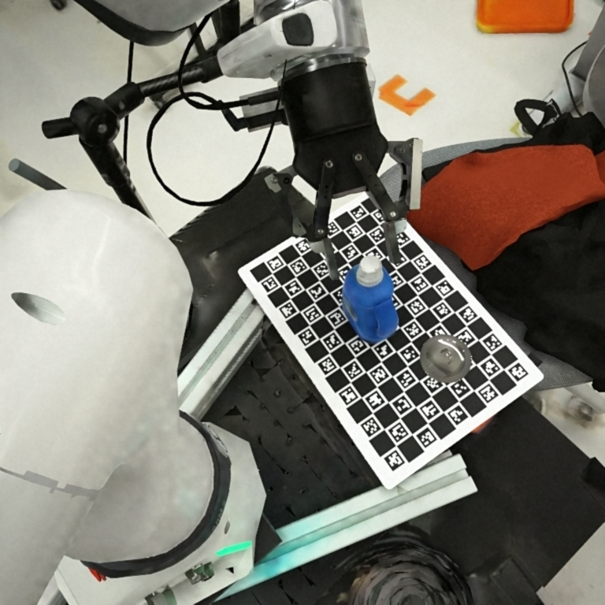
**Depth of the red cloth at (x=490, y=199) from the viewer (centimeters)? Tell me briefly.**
In camera coordinates, the red cloth at (x=490, y=199) has a depth of 86.0 cm.

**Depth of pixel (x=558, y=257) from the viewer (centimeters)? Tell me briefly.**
In camera coordinates, pixel (x=558, y=257) has a depth of 77.6 cm.

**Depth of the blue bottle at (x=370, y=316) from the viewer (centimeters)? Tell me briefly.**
In camera coordinates, the blue bottle at (x=370, y=316) has a depth of 54.8 cm.

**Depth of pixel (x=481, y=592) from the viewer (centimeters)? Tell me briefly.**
In camera coordinates, pixel (x=481, y=592) has a depth of 54.8 cm.

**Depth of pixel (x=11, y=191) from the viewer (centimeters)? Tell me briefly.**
In camera coordinates, pixel (x=11, y=191) has a depth of 181.5 cm.

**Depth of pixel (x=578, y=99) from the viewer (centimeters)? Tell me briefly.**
In camera coordinates, pixel (x=578, y=99) has a depth of 166.2 cm.

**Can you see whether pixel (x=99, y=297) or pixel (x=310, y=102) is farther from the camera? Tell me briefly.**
Ranking pixel (x=99, y=297) and pixel (x=310, y=102) by depth, the farther comes out as pixel (x=310, y=102).

